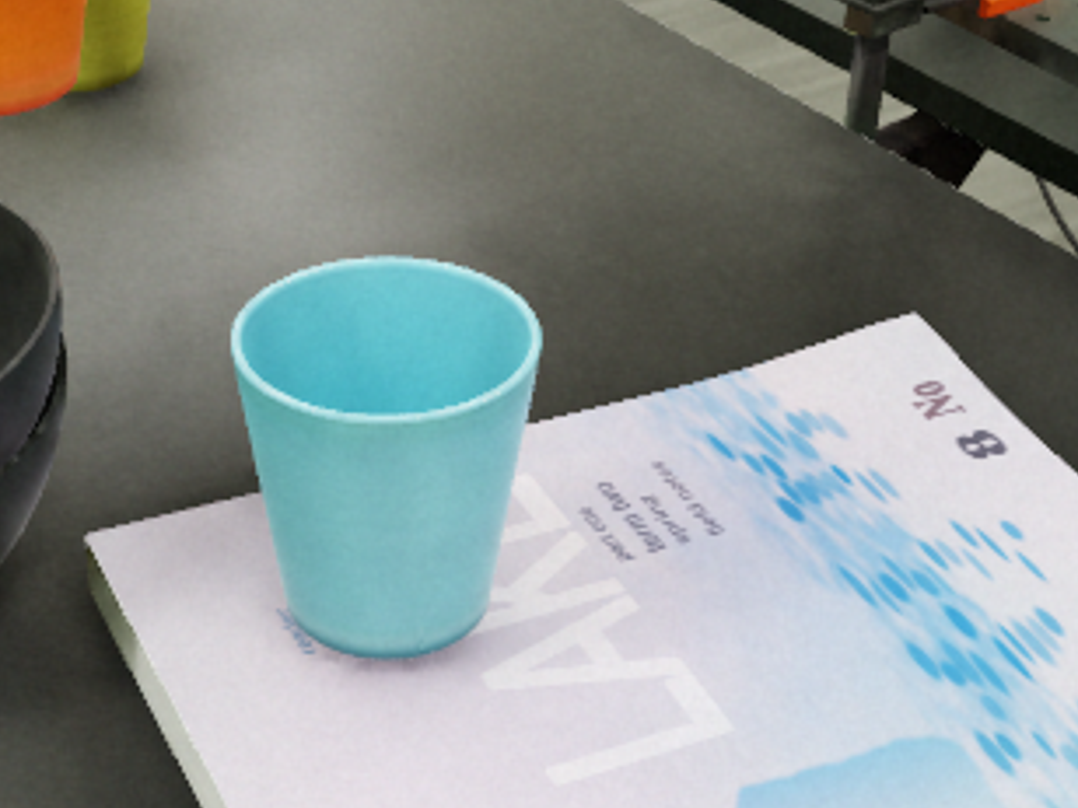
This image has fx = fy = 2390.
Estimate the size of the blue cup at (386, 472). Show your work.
Actual size ≈ 10.5 cm
Endpoints: (386, 259), (386, 660)
Size in the image = 660 - 259 = 401 px
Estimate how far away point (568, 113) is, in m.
0.945
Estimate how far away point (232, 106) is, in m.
0.947
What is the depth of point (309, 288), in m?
0.628
